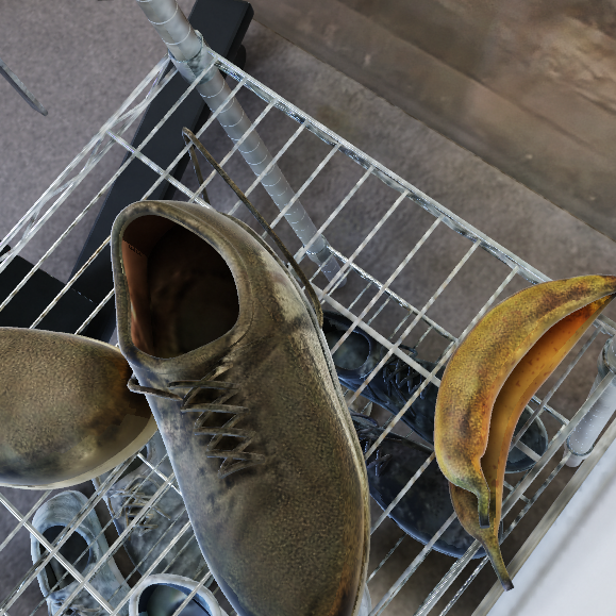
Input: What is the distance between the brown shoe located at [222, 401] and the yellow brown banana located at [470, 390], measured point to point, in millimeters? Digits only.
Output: 136
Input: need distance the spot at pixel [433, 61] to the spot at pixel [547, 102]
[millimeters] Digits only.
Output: 174
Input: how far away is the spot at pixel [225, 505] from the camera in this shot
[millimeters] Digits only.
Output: 479
